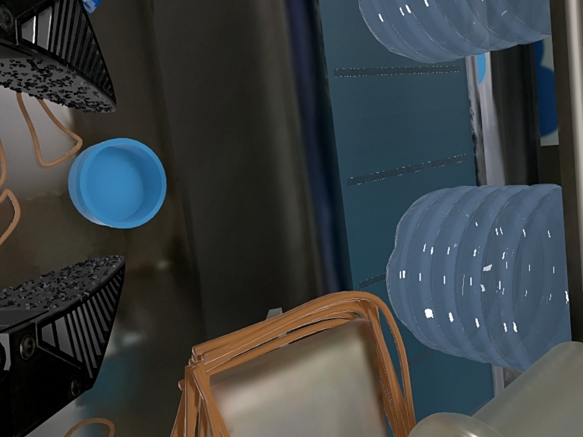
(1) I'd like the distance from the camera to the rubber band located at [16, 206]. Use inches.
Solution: 8 inches
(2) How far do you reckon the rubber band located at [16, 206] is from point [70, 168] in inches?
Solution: 1 inch
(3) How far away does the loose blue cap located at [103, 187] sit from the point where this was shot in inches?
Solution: 9 inches
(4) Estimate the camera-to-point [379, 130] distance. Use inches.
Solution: 8 inches
